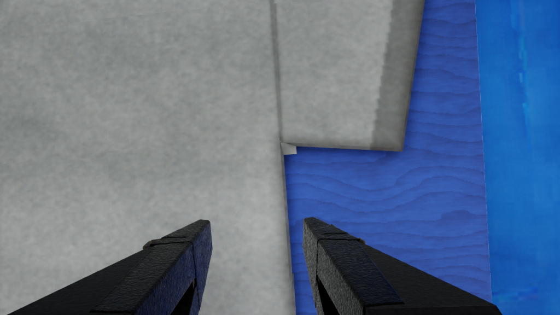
**Question:** Sideways adjustment for the spot at pixel (499, 91)? Reply in plain English.
**Answer:** Should be 5.4 in to the right.

**Question:** Which way is the spot at pixel (454, 170), left or right of the gripper jaws? Reply in plain English.
**Answer:** Looks like right.

**Question:** Checking: how far is the spot at pixel (454, 170) from my camera right now? Reply in plain English.
**Answer:** About 9.1 in.

**Question:** What movement along the gripper's own three axes takes its tips to the spot at pixel (364, 103)? Reply in plain English.
**Answer:** Head 1.9 in to the right, 0.3 in up and 3.0 in forward.

**Question:** what is distance of the spot at pixel (499, 91) to the camera
Reply in plain English.
**Answer:** Roughly 11.9 in from the viewpoint.

